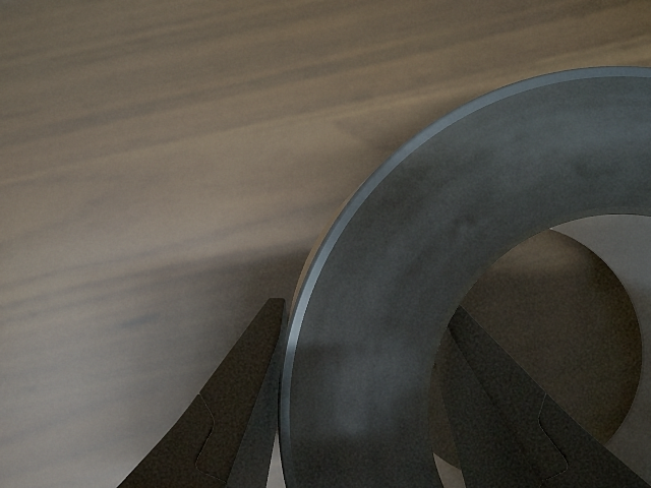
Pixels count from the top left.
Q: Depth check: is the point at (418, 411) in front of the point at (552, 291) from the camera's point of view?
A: Yes
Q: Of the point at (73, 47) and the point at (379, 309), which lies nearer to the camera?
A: The point at (379, 309)
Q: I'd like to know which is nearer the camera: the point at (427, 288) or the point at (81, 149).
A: The point at (427, 288)
